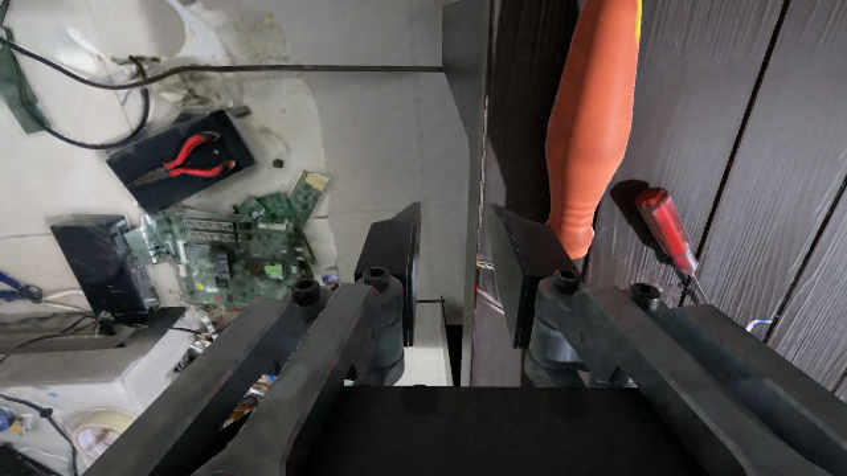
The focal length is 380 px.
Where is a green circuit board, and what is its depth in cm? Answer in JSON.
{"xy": [248, 245], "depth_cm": 57.6}
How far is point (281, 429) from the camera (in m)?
0.039
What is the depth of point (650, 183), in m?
0.181
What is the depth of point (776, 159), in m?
0.175
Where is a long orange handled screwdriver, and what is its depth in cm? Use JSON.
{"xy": [592, 77], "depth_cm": 13.5}
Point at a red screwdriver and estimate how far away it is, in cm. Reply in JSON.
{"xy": [657, 214], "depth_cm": 17.4}
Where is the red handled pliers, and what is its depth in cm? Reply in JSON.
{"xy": [216, 172], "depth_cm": 49.6}
